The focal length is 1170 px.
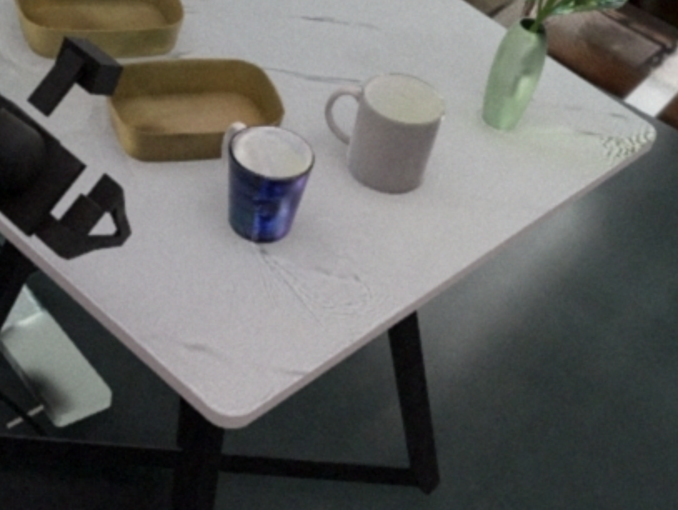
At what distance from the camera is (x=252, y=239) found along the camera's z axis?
1.106 meters

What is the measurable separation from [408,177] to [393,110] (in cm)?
8.1

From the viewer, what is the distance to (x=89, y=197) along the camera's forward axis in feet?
2.853

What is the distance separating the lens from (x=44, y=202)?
2.776 ft

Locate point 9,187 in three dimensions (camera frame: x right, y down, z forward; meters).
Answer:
(-0.231, -0.047, 0.843)

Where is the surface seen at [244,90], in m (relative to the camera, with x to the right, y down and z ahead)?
(-0.100, -0.174, 1.267)

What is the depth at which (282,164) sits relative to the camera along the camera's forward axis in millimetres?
1120

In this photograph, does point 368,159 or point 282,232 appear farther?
point 368,159

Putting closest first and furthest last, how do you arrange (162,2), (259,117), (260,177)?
(260,177) → (259,117) → (162,2)

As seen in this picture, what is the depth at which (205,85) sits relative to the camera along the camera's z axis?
4.123ft

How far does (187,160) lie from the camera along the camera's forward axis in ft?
3.868

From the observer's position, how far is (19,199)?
0.855 m

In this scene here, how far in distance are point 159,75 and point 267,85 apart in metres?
0.111

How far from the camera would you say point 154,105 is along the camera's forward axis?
1233 mm

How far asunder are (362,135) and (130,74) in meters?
0.245

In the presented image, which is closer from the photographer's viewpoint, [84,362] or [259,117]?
[259,117]

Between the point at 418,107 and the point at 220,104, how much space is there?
0.690 ft
